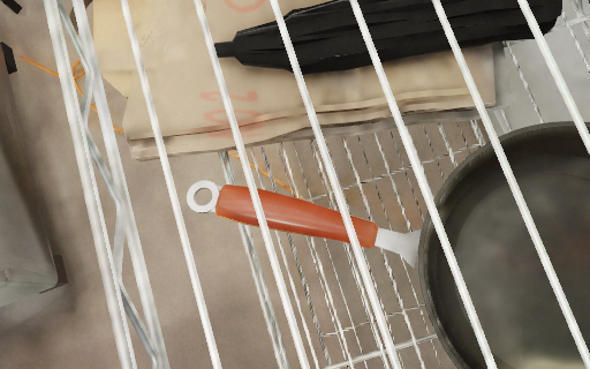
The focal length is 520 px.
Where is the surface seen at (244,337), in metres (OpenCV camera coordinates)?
(-0.112, 0.340, 1.157)

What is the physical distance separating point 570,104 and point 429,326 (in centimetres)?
100.4

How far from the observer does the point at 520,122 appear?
40.96 inches

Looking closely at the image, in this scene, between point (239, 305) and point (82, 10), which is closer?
point (82, 10)

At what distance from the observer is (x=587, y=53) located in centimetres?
73.8

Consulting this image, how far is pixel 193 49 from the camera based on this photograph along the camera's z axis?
525mm

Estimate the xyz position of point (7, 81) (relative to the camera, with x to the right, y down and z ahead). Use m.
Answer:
(-0.728, -0.261, 1.314)

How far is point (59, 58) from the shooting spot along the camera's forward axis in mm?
215

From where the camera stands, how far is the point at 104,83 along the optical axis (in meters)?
1.340

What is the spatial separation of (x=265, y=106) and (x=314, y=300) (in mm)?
735

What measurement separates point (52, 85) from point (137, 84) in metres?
0.970

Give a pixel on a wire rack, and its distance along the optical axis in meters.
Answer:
(107,261), 0.195 meters

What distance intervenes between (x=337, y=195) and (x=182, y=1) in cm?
41.9

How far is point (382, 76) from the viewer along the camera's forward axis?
0.647 feet

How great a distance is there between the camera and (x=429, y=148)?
1.199 m

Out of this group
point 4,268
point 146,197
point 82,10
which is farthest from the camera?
point 146,197

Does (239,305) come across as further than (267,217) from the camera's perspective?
Yes

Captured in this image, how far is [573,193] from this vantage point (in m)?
0.467
